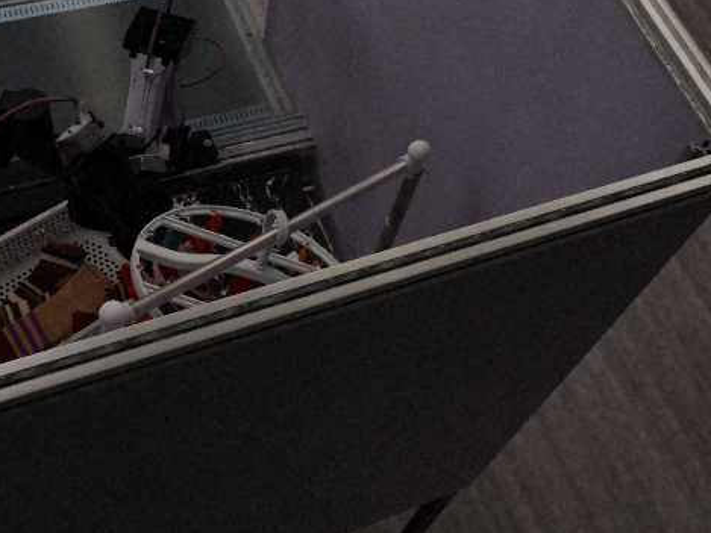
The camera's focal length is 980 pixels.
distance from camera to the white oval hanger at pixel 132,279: 4.1 feet
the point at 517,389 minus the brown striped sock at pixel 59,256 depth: -1.5 feet
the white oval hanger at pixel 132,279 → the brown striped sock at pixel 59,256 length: 1.9 feet
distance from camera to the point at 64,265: 5.8 feet
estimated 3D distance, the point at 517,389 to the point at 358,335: 1.6 feet
